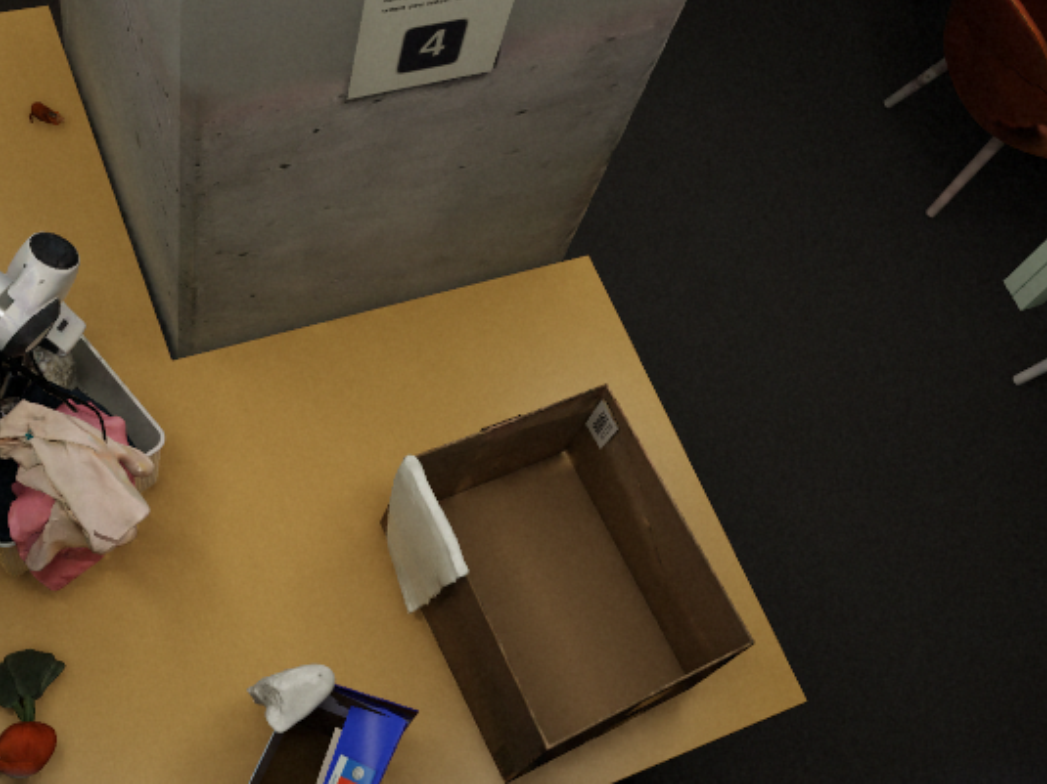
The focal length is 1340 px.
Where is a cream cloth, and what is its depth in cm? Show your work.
Position in the image: (83, 505)
Edges: (60, 412), (102, 555)
Size in the image = √((102 − 60)² + (555 − 412)²) = 149 px
True size ≈ 21.0 cm
Depth = focal length × true size ÷ size in the image = 1340 × 21.0 ÷ 149 = 188.9 cm
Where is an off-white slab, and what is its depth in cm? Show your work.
Position in the image: (423, 562)
Edges: (395, 479), (438, 592)
Size in the image = √((438 − 395)² + (592 − 479)²) = 121 px
True size ≈ 18.3 cm
Depth = focal length × true size ÷ size in the image = 1340 × 18.3 ÷ 121 = 202.7 cm
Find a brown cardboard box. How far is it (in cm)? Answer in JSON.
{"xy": [541, 546], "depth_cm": 227.2}
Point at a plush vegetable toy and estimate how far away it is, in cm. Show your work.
Position in the image: (40, 667)
Edges: (9, 778), (19, 651)
Size in the image = √((19 − 9)² + (778 − 651)²) = 127 px
True size ≈ 18.7 cm
Depth = focal length × true size ÷ size in the image = 1340 × 18.7 ÷ 127 = 197.3 cm
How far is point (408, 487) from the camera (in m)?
2.02
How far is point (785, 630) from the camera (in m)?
3.14
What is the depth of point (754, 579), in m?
3.19
